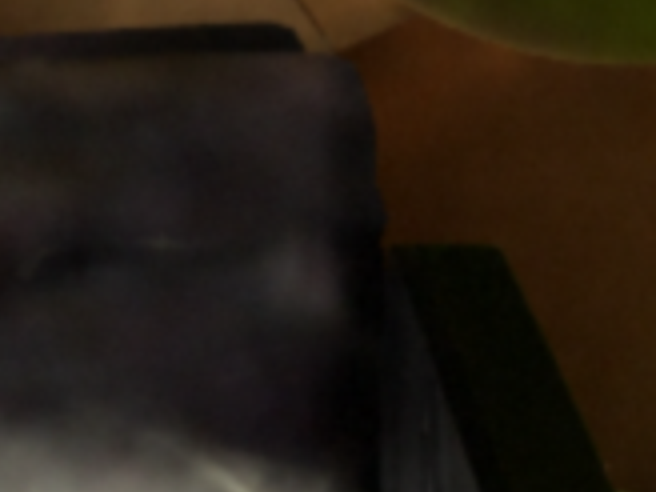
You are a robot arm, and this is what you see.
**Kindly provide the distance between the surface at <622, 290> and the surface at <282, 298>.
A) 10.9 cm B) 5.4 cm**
B) 5.4 cm

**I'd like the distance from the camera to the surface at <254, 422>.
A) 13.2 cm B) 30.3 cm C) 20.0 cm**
A) 13.2 cm

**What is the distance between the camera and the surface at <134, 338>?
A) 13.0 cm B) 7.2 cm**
A) 13.0 cm

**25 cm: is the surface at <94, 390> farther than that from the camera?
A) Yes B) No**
B) No

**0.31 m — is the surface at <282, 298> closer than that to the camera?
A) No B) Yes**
B) Yes

